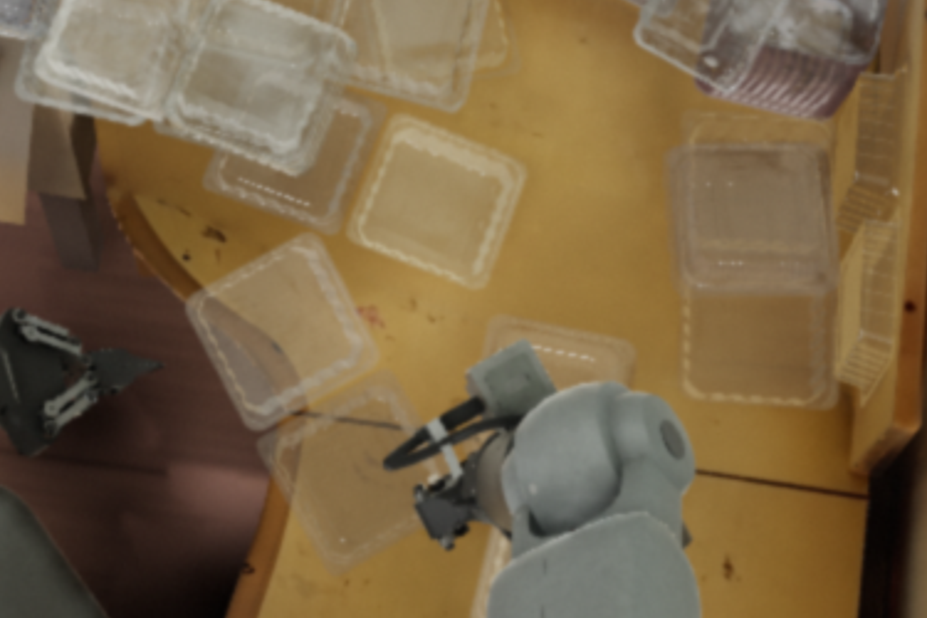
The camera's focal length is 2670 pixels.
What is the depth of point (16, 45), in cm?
195.9
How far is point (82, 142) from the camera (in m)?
2.229
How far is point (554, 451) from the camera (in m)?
1.432
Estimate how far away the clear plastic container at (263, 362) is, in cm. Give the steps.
Physical size ≈ 10.4 cm
Opposite edges: (215, 368), (350, 295)
Size in pixels = √((350 - 215)² + (368 - 295)²) = 153 px
Distance = focal length × physical size / size in pixels = 2670 × 10.4 / 153 = 181.5 cm
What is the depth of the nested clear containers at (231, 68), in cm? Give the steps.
Physical size ≈ 20.7 cm
Opposite edges: (61, 5), (338, 108)
Size in pixels = √((338 - 61)² + (108 - 5)²) = 296 px
Distance = focal length × physical size / size in pixels = 2670 × 20.7 / 296 = 186.7 cm
